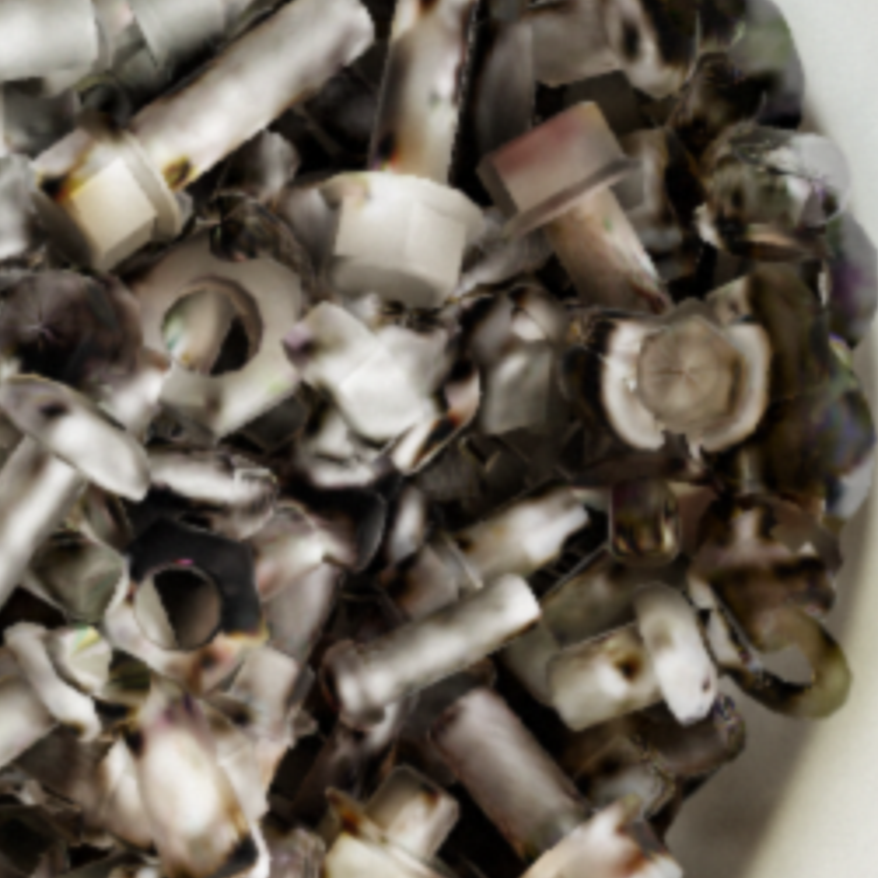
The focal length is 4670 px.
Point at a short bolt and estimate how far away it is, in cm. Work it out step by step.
Pixel: (652, 666)
Edges: (549, 659), (712, 649)
Size in the image = √((712 - 549)² + (659 - 649)²) = 163 px
Real size ≈ 1.3 cm
Depth = focal length · real size / size in the image = 4670 · 1.3 / 163 = 37.2 cm
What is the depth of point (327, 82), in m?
0.381
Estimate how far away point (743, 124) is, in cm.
38.6
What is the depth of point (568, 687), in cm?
36.5
